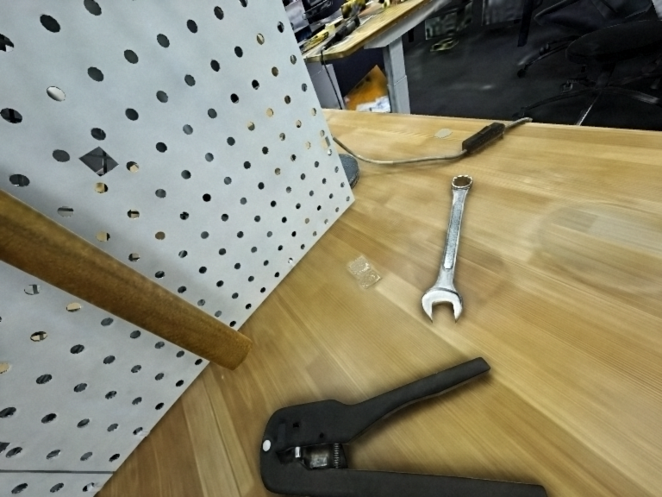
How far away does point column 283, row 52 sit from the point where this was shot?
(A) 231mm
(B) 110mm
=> (A)
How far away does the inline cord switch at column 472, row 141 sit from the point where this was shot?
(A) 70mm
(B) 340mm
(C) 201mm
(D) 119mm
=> (B)
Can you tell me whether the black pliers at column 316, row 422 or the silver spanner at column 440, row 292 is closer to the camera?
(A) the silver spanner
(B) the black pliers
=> (B)
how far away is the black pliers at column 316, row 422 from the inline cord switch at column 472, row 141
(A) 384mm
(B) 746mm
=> (A)
